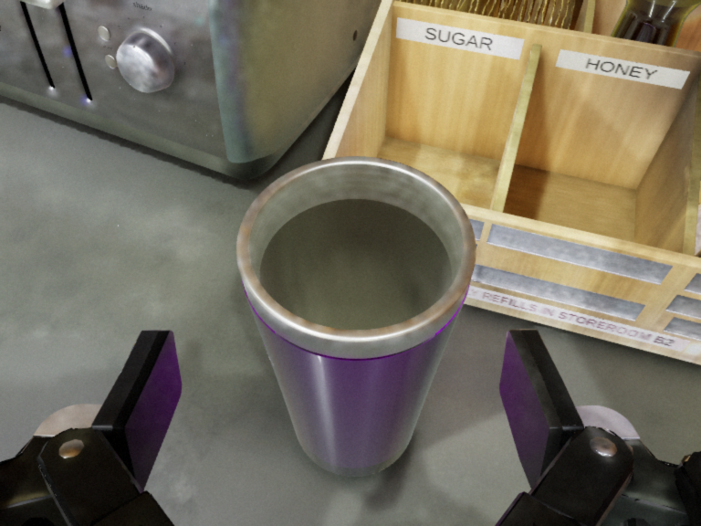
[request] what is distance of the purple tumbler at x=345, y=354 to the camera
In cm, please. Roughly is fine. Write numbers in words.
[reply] Nineteen centimetres.
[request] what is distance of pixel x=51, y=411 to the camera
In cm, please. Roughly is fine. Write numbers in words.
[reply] Thirty-four centimetres.
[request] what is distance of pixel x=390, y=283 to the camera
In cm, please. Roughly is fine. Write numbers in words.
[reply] Twenty-eight centimetres.
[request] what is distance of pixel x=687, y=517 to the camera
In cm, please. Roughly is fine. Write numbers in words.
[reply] Eleven centimetres.
